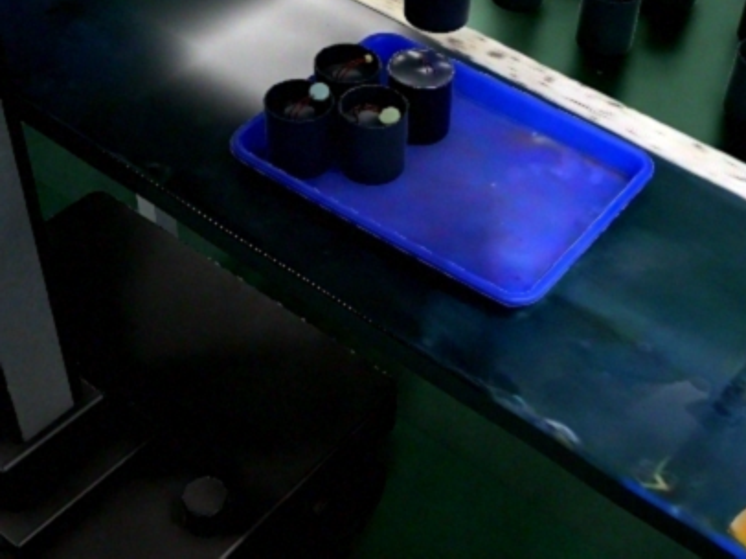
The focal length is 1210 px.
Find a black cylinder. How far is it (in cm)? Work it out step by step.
Pixel: (614, 17)
Endpoints: (578, 8), (637, 18)
Size in the image = √((637 − 578)² + (18 − 8)²) = 60 px
Actual size ≈ 6.2 cm
Distance from the camera = focal length × actual size ÷ size in the image = 1210 × 6.2 ÷ 60 = 125.0 cm
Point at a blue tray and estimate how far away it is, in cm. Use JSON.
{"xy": [498, 153], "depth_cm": 115.7}
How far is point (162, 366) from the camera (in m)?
1.552
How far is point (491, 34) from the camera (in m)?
1.309
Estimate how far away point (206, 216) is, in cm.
107.1
